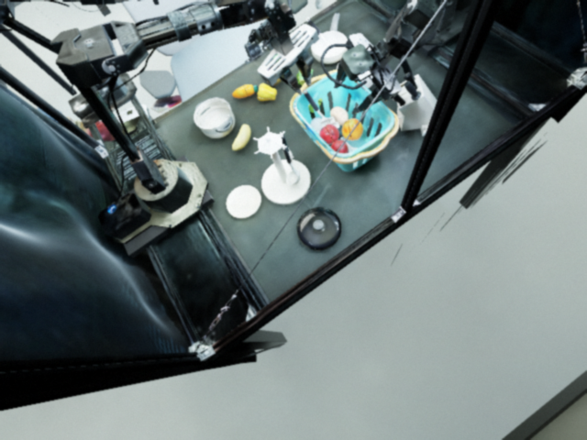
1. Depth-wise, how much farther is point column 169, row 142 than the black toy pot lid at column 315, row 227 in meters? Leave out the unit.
0.227
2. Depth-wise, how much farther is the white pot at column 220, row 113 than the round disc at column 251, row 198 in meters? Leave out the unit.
0.133
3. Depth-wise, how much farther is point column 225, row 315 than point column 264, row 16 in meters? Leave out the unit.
0.193
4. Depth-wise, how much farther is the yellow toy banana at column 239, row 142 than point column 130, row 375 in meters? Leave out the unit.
0.414
